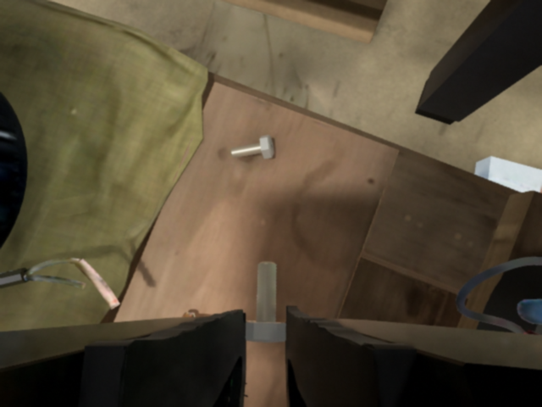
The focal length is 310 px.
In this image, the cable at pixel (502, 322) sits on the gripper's right.
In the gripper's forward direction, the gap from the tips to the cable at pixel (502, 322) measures 33mm.
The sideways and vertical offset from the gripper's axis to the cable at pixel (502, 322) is 86mm to the right and 11mm down.
